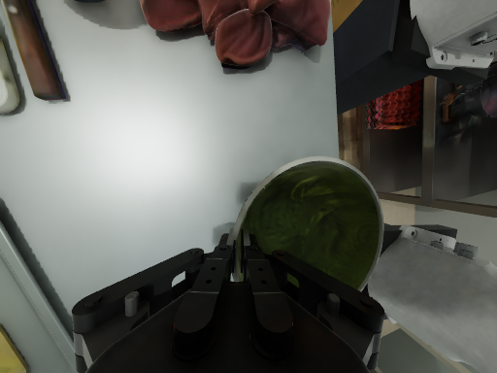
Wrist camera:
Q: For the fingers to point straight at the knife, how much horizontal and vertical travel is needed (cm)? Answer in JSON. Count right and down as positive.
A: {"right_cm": -18.8, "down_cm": -17.2}
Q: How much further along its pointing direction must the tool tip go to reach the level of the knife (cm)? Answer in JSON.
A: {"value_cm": 2.7}
